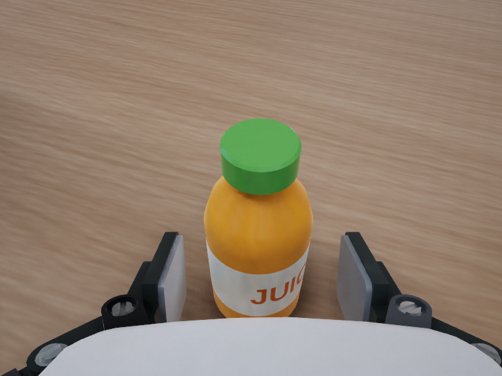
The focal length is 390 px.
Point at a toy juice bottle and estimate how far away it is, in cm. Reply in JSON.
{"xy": [251, 275], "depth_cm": 14.2}
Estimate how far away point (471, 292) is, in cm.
19.3
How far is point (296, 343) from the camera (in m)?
0.083
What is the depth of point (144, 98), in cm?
30.7
